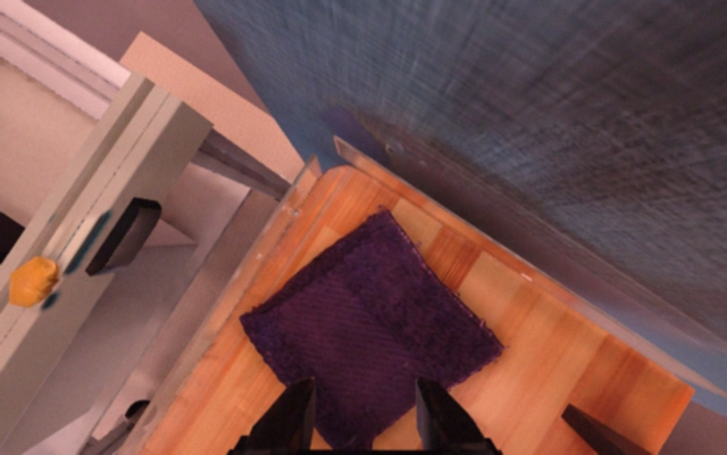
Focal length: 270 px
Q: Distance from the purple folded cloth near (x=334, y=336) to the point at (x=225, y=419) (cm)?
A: 8.5 centimetres
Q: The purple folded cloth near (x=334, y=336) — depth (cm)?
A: 15.6 centimetres
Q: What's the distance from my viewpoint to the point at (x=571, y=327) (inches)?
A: 6.5 inches
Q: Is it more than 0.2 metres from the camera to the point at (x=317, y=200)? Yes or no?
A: No
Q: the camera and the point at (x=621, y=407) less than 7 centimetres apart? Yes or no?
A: No
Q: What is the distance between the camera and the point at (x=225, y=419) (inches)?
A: 6.5 inches
